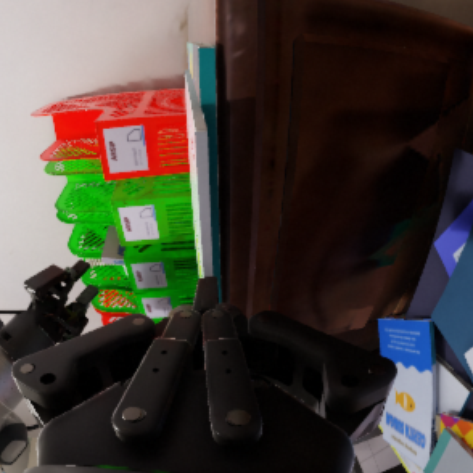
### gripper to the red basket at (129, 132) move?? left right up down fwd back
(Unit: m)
0.110 meters to the left / 0.096 meters up / 0.222 meters forward.

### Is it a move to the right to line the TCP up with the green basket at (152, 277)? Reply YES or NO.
NO.

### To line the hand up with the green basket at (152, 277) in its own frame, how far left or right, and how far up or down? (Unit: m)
0.112 meters to the left / 0.134 meters down.

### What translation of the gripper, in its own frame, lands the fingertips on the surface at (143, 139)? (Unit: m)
0.093 meters to the left / 0.087 meters up / 0.228 meters forward.

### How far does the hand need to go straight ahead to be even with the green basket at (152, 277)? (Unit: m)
0.305 meters.

